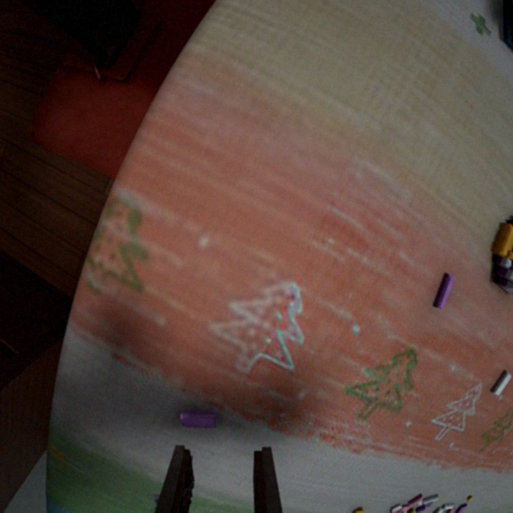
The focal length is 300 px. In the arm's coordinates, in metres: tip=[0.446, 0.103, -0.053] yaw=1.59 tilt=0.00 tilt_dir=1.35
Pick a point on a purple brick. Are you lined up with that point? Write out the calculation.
Purple brick: at (187, 416)
Where the gripper would land: (226, 418)
Offset right in the picture ≈ -0.018 m
Offset up in the picture ≈ 0.003 m
Picture right, in the arm's axes = (cos(yaw), sin(yaw)) = (cos(1.59), sin(1.59)) = (-0.019, 1.000)
Picture up, in the arm's axes = (-sin(yaw), cos(yaw)) = (-1.000, -0.019)
Move = offset right × picture right + offset up × picture up = -0.018 × (-0.019, 1.000) + 0.003 × (-1.000, -0.019) = (-0.003, -0.018) m
Target = tip + move = (0.446, 0.103) + (-0.003, -0.018) = (0.443, 0.085) m
Distance to move = √((-0.003)² + (-0.018)²) = 0.018 m
Lined up (within 0.02 m)? 0.018 < 0.02, so yes
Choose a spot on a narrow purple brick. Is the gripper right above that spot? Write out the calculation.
Narrow purple brick: at (441, 295)
Where the gripper would land: (226, 418)
Offset right in the picture ≈ 0.095 m
Offset up in the picture ≈ 0.060 m
Picture right, in the arm's axes = (cos(yaw), sin(yaw)) = (cos(1.59), sin(1.59)) = (-0.019, 1.000)
Picture up, in the arm's axes = (-sin(yaw), cos(yaw)) = (-1.000, -0.019)
Move = offset right × picture right + offset up × picture up = 0.095 × (-0.019, 1.000) + 0.060 × (-1.000, -0.019) = (-0.062, 0.094) m
Target = tip + move = (0.446, 0.103) + (-0.062, 0.094) = (0.384, 0.197) m
Distance to move = √((-0.062)² + 0.094²) = 0.113 m
Lined up (within 0.02 m)? 0.113 ≥ 0.02, so no
